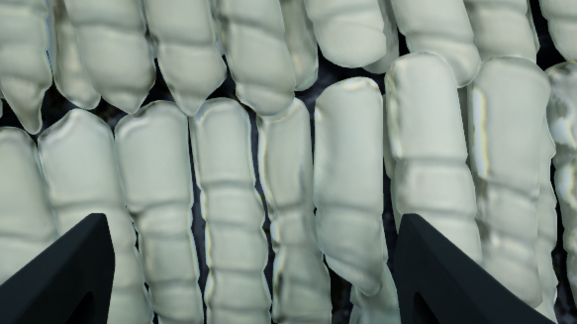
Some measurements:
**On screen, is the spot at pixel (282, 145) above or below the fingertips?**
Above

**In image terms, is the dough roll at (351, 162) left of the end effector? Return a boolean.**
False

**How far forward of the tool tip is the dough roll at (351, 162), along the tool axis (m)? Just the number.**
0.052

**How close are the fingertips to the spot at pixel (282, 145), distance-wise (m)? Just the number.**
0.076

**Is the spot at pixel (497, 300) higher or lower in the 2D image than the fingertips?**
Lower

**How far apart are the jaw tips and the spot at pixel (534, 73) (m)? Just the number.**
0.111

